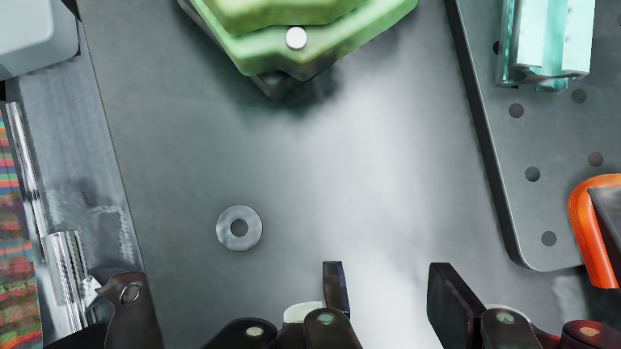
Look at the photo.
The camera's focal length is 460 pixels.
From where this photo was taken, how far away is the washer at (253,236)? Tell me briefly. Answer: From the viewpoint of this photo, the washer at (253,236) is 18.4 cm away.
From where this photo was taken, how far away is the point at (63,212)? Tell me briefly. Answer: From the viewpoint of this photo, the point at (63,212) is 102.5 cm away.
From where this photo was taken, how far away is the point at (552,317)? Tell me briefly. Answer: From the viewpoint of this photo, the point at (552,317) is 18.6 cm away.
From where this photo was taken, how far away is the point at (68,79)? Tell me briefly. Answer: From the viewpoint of this photo, the point at (68,79) is 104.2 cm away.
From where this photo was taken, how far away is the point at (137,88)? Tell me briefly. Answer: From the viewpoint of this photo, the point at (137,88) is 19.0 cm away.
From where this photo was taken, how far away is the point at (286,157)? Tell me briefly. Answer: From the viewpoint of this photo, the point at (286,157) is 18.9 cm away.
